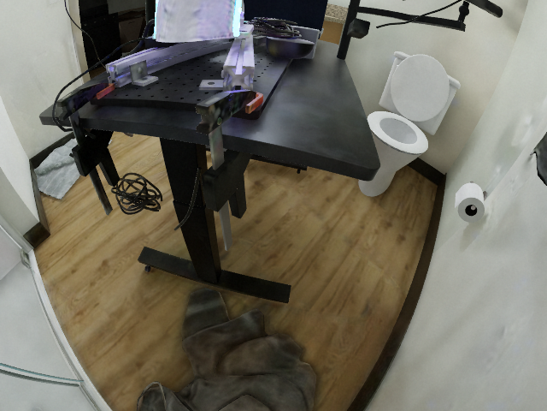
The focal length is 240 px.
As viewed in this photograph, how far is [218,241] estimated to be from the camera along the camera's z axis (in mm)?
1008

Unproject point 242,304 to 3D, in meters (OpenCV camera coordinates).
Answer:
(-0.119, 0.375, 0.837)

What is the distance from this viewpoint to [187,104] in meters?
0.272

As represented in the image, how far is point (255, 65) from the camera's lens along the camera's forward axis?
1.340 feet

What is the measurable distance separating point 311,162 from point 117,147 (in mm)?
1619

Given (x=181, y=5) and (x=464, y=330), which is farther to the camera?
(x=464, y=330)

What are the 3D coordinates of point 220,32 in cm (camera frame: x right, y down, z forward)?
(-7.9, -25.8, 28.1)

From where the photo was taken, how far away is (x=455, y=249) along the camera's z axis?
2.323ft

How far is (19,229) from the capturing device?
66.7cm

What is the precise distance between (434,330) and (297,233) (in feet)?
2.358

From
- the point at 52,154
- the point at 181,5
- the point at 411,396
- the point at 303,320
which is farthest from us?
the point at 52,154

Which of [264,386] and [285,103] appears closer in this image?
[285,103]

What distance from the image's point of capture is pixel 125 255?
2.904ft

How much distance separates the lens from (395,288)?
0.937 meters

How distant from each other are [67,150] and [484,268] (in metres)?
2.391

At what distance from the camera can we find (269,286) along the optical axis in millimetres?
826

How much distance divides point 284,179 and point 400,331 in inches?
38.08
